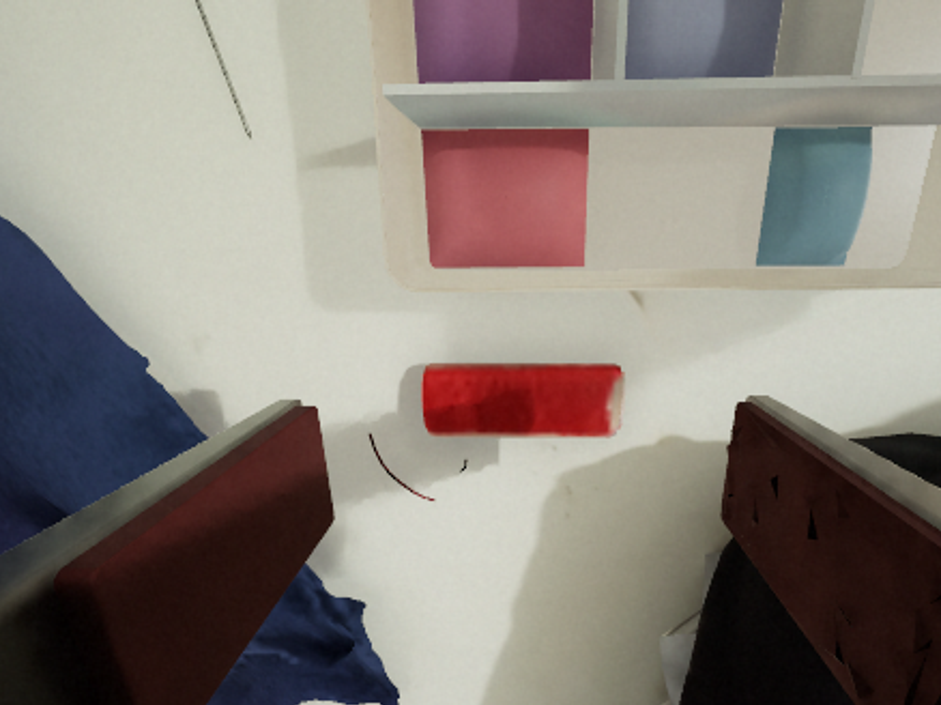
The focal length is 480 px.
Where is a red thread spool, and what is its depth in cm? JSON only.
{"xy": [508, 392], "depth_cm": 11.9}
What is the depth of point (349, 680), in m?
0.15
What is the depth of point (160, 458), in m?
0.12
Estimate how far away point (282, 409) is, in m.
0.07
